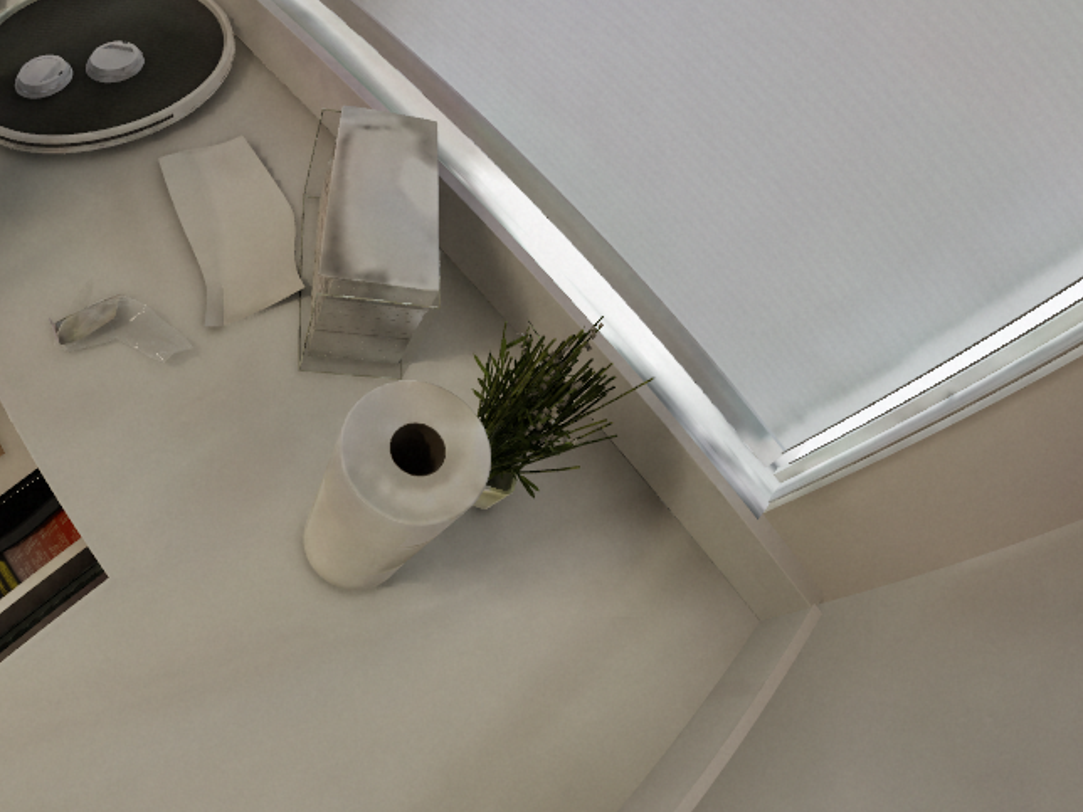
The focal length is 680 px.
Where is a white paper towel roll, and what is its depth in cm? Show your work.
Position in the image: (402, 444)
Edges: (341, 429), (434, 537)
Span in pixels = sqrt((434 - 341)**2 + (537 - 429)**2) = 143 px
Real span ~ 10.7 cm
Depth = focal length * real span / span in pixels = 680 * 10.7 / 143 = 50.9 cm
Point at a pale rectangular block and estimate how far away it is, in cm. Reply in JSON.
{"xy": [382, 219], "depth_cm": 68.5}
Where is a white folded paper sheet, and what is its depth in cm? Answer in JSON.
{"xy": [224, 202], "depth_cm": 82.0}
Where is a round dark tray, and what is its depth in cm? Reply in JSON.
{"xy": [180, 58], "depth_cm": 85.7}
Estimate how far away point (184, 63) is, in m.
0.855
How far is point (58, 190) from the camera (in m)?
0.739
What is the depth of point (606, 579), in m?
0.818
